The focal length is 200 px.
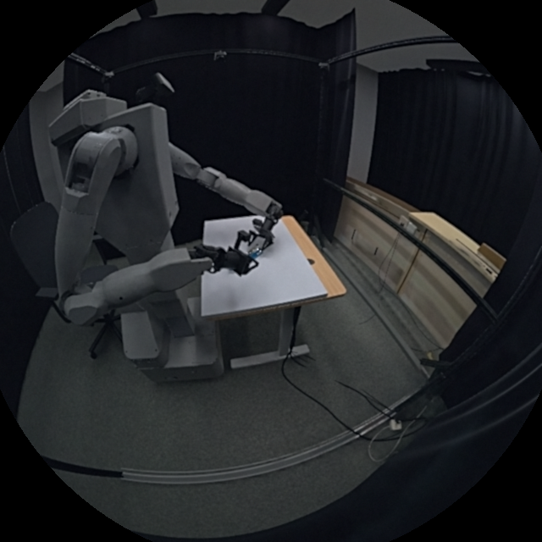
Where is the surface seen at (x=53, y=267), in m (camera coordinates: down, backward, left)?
(-0.026, -0.810, 1.467)

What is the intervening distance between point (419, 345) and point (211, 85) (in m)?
2.958

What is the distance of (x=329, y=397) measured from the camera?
1001mm

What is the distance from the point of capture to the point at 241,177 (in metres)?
2.072

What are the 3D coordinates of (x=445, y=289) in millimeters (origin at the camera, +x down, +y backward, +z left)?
(138, -1138, -1323)

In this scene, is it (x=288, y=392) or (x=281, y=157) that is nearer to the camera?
(x=288, y=392)

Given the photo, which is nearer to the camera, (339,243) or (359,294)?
(359,294)

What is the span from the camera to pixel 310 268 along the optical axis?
0.908 metres

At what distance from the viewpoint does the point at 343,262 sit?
2.043m

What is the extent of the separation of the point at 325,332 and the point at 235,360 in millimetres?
656

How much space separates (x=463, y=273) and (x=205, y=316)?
1609 mm

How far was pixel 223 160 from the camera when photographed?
1923 mm

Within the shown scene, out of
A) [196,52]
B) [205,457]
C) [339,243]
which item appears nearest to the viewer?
[205,457]

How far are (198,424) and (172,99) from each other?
2548 mm

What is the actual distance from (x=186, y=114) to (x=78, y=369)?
240.8 cm

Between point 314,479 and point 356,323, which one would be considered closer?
point 314,479

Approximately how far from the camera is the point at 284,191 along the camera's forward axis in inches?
89.98

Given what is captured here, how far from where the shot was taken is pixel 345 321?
4.765 ft

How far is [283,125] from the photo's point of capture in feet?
5.816

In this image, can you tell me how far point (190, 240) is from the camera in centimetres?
227.1

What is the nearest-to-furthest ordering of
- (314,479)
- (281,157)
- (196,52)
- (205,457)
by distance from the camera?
1. (314,479)
2. (205,457)
3. (196,52)
4. (281,157)

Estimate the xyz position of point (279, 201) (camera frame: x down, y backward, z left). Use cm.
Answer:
(-82.9, -235.0, -9.7)

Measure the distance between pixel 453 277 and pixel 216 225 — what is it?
4.742 feet
